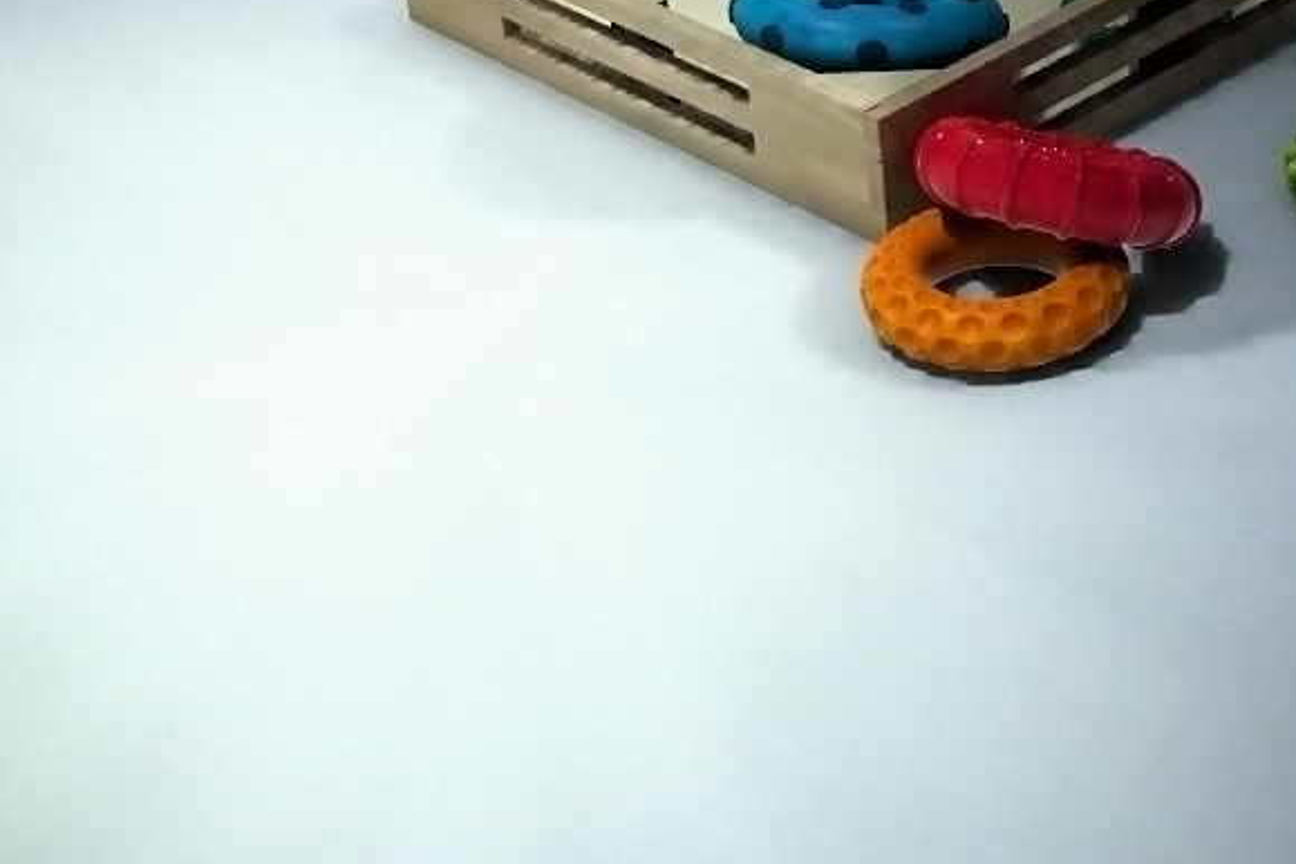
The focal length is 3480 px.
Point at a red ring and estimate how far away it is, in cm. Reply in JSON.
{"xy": [1030, 193], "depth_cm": 111.5}
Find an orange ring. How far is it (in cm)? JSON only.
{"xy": [1041, 323], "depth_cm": 110.7}
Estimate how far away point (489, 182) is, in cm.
126.9
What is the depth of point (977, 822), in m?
0.936
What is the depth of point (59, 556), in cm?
109.6
